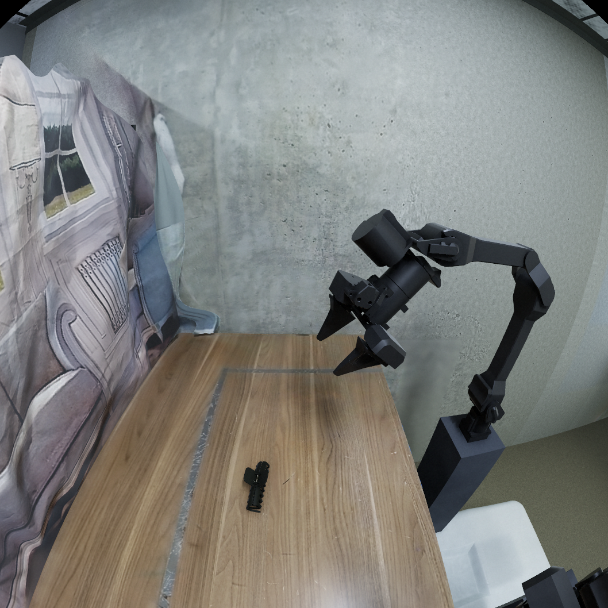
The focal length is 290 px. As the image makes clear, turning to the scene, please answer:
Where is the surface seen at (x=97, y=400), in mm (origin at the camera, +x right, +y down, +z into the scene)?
(-438, 195, 490)

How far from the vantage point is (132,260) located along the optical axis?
76.2 cm

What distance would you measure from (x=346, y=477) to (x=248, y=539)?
0.23m

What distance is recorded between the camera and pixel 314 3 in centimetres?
58.9

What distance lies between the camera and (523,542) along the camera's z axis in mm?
602

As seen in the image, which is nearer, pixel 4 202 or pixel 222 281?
pixel 4 202

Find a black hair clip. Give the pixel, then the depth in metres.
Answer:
[260, 482], 0.458 metres

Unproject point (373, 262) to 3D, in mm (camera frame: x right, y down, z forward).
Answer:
(231, -139, 959)

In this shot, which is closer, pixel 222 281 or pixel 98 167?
pixel 98 167

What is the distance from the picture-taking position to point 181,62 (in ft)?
2.19

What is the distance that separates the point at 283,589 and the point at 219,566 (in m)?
0.11

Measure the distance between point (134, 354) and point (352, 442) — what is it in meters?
0.61

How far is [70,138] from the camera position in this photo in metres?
0.43

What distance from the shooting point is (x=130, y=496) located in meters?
0.43

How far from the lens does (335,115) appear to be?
30.07 inches

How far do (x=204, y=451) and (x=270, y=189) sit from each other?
0.75 meters

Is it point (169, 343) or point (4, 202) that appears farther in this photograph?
point (169, 343)

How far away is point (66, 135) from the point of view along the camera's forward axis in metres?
0.41
